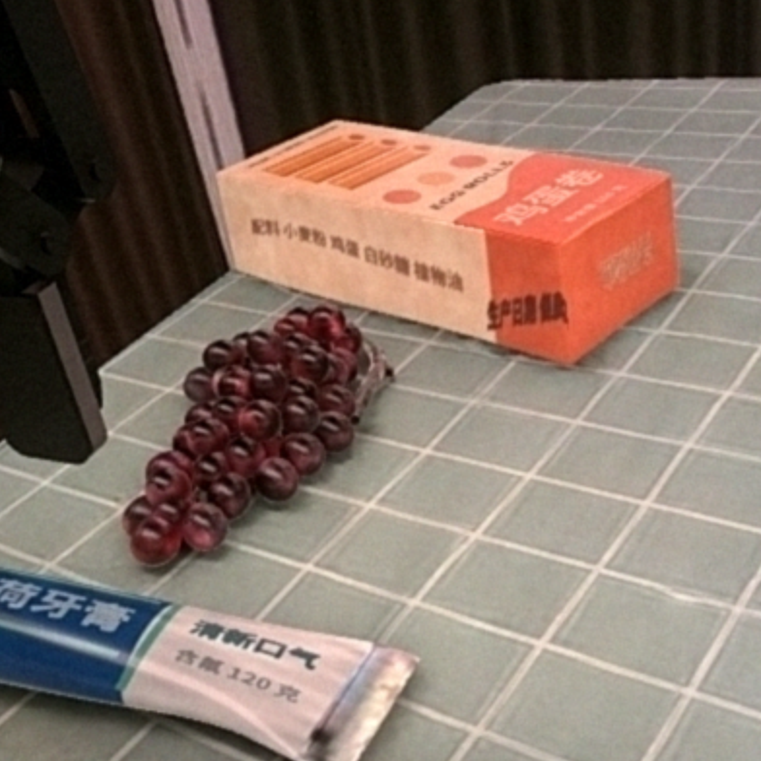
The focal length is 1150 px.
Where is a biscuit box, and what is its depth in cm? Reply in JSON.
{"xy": [546, 226], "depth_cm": 46.7}
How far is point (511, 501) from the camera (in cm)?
41.2
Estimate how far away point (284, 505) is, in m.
0.433
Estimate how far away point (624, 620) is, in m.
0.353
